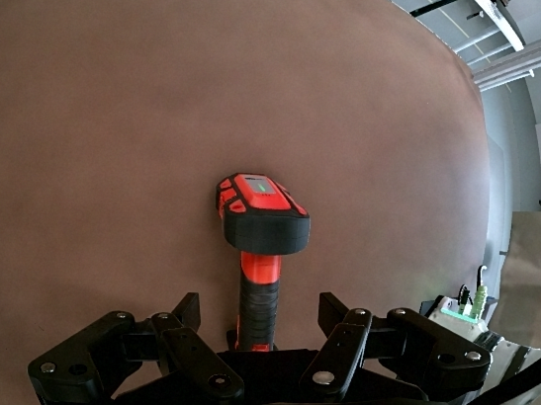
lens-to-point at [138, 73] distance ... 22.7 centimetres
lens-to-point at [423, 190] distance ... 34.9 centimetres
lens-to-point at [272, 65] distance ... 27.5 centimetres
